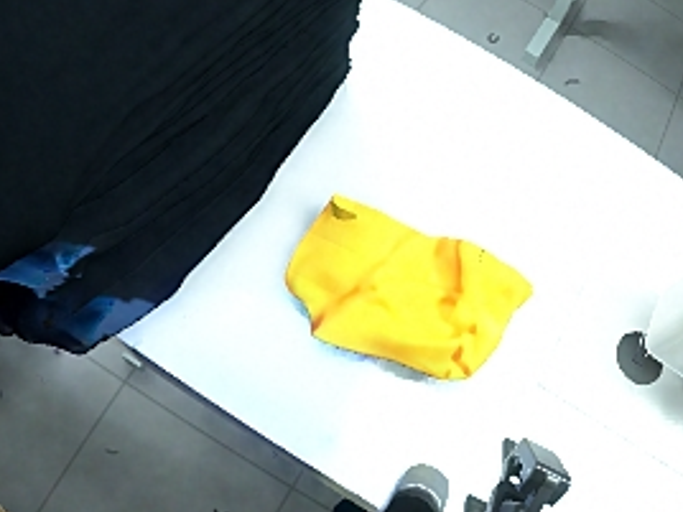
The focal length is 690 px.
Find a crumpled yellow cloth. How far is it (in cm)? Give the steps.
Pixel: (391, 271)
Opposite edges: (293, 255), (504, 330)
Apparent span = sqrt((504 - 293)^2 + (330 - 255)^2) = 224 px
True span: about 21.1 cm
Distance = focal length * true span / apparent span = 690 * 21.1 / 224 = 65.0 cm
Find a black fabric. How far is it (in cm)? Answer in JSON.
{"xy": [62, 334], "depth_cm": 55.7}
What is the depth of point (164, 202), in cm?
52.7
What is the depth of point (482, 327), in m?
0.627
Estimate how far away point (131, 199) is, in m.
0.501
